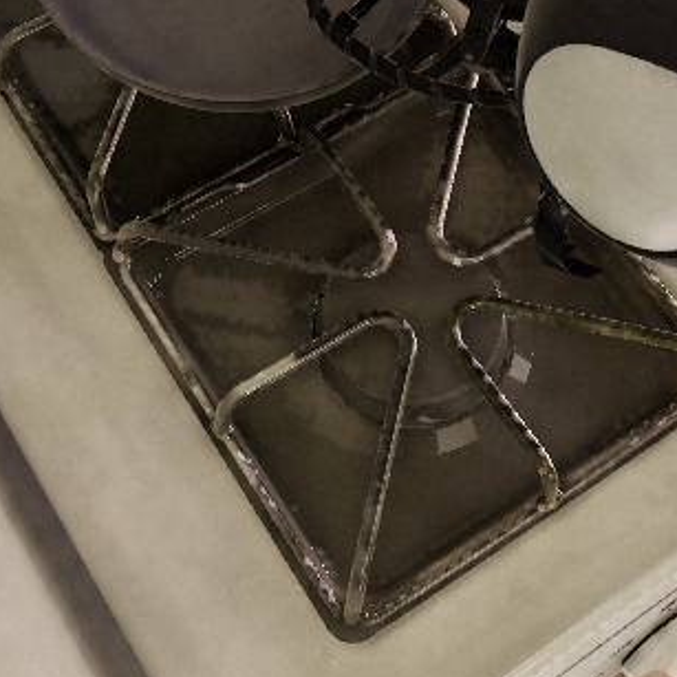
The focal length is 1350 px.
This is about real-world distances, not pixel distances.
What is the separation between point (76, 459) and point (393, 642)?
16.1 centimetres

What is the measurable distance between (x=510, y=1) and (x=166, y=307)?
9.91 inches

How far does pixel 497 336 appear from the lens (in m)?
0.64

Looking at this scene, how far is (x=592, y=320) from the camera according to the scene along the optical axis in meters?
0.61

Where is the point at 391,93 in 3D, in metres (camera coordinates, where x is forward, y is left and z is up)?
(0.696, -0.027, 0.127)

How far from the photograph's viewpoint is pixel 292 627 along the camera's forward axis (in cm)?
60.4

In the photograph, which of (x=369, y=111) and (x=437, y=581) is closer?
(x=437, y=581)

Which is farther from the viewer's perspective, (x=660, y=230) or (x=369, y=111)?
(x=369, y=111)

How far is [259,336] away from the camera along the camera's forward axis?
676 millimetres

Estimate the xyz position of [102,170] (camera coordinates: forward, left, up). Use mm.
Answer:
(648, 112, 80)

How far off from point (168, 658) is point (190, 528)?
2.24 inches

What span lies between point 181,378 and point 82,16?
0.18 m

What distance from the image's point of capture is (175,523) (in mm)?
616

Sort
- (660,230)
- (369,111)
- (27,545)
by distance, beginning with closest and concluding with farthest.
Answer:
(660,230) < (27,545) < (369,111)

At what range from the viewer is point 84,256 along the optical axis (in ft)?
2.19

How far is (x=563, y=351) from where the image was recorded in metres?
0.67

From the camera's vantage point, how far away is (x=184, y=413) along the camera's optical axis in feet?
2.10
